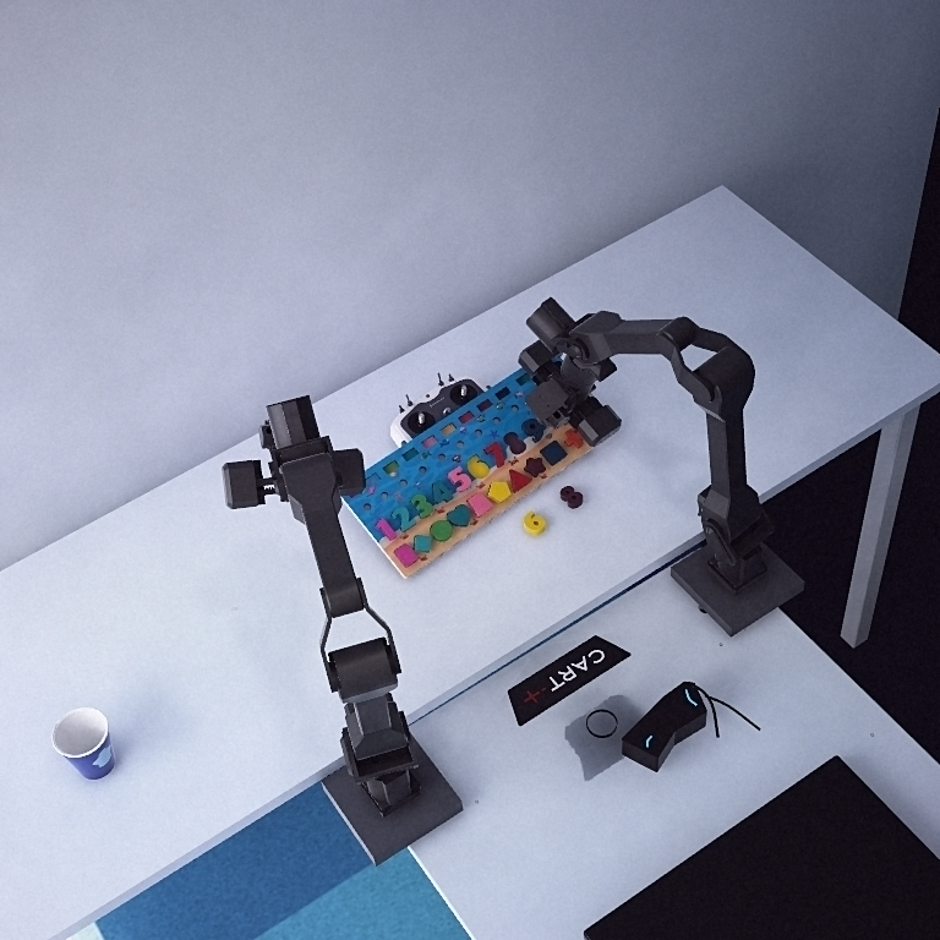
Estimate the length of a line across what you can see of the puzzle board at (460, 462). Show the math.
True span ≈ 17.7 cm
Endpoints: (434, 424), (497, 515)
Apparent span = √((497 - 434)² + (515 - 424)²) = 111 px
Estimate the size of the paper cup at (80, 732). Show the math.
True span ≈ 10.0 cm
Endpoints: (63, 715), (113, 765)
Apparent span = √((113 - 63)² + (765 - 715)²) = 71 px
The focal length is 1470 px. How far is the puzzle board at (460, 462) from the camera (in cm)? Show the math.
Depth = focal length · true span / apparent span = 1470 · 17.7 / 111 = 234.4 cm
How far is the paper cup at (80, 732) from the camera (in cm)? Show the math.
Depth = focal length · true span / apparent span = 1470 · 10.0 / 71 = 207.0 cm
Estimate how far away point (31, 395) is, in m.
2.16
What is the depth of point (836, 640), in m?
3.00
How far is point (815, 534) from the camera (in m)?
3.18
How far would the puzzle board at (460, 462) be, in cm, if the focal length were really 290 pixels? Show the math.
Depth = focal length · true span / apparent span = 290 · 17.7 / 111 = 46.2 cm
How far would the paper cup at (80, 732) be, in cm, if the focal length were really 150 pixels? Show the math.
Depth = focal length · true span / apparent span = 150 · 10.0 / 71 = 21.1 cm
